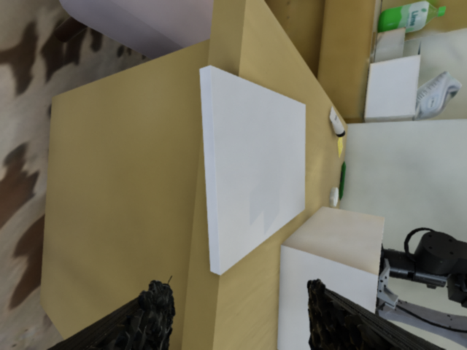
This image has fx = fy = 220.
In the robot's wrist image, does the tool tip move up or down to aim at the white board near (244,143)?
Up.
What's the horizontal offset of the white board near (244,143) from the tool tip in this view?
Right by 1.0 cm.
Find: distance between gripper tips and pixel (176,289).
30.3 cm.
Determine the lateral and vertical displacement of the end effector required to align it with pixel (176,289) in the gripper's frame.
Left by 8.9 cm and down by 17.7 cm.
